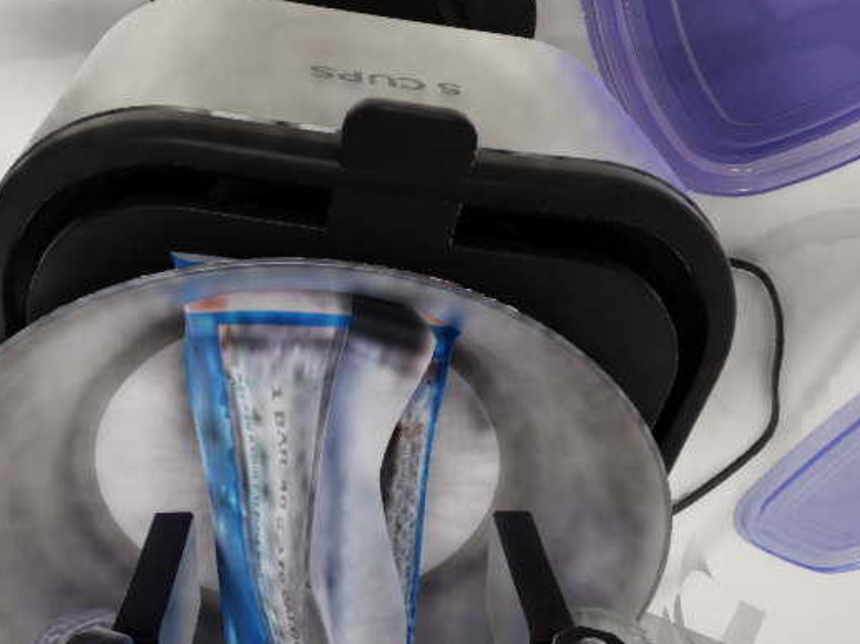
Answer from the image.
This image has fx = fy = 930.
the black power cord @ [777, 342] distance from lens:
47 centimetres.
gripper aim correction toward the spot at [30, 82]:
Left 13 centimetres, up 6 centimetres.
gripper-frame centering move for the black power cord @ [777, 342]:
Right 22 centimetres, down 6 centimetres.
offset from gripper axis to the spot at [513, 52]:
Right 4 centimetres, up 9 centimetres.
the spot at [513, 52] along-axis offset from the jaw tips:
6 centimetres.
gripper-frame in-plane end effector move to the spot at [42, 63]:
Left 13 centimetres, up 7 centimetres.
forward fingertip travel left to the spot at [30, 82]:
26 centimetres.
